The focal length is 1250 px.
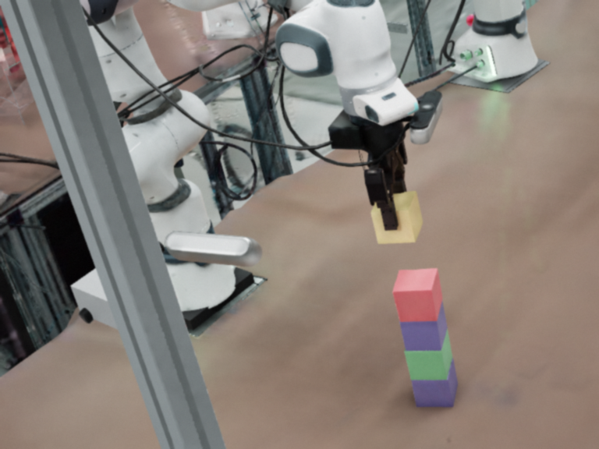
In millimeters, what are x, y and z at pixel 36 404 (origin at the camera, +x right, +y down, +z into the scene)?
(-476, 325, 2260)

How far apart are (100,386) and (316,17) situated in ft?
2.772

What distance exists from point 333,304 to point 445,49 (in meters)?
0.933

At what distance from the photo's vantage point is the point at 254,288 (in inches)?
95.58

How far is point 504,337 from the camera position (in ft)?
6.985

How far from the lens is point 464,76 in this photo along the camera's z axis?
300.7 centimetres

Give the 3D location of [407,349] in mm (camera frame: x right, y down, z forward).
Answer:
(170, 197, 1963)

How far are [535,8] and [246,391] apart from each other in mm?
1564

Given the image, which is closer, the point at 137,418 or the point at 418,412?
the point at 418,412

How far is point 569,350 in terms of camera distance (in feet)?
6.771

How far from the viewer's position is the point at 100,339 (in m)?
2.392

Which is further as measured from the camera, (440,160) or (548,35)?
(548,35)

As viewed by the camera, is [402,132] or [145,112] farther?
[145,112]

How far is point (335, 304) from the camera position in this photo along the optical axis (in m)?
2.321

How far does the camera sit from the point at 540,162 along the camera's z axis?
2.596m

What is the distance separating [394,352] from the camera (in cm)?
216.0

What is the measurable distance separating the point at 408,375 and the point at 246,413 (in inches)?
11.00
